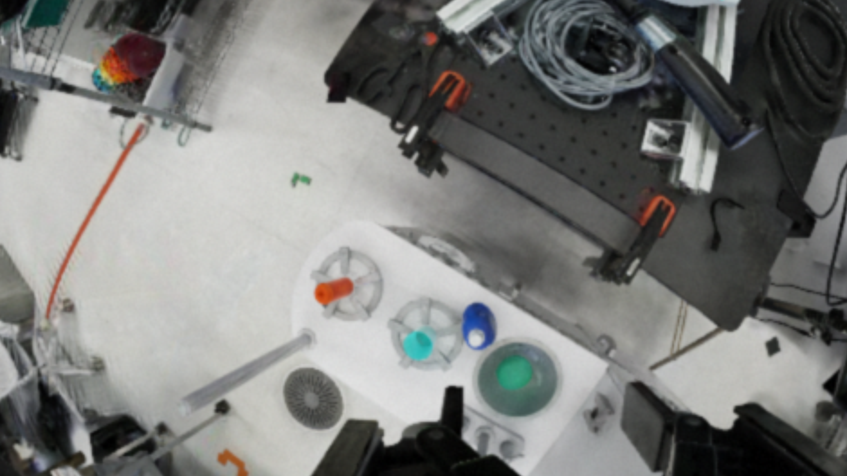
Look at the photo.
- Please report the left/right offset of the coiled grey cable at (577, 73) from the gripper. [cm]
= 8.2 right
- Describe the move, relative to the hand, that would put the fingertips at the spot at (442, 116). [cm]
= 6.1 left, 19.1 up, 30.2 forward
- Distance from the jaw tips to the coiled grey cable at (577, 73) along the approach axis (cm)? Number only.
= 25.4
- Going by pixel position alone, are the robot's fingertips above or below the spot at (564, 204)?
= below
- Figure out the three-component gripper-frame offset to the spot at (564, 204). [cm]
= 7.3 right, 9.1 up, 28.4 forward
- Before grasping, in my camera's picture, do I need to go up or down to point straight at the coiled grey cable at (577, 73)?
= up
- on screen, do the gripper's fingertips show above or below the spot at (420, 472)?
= above
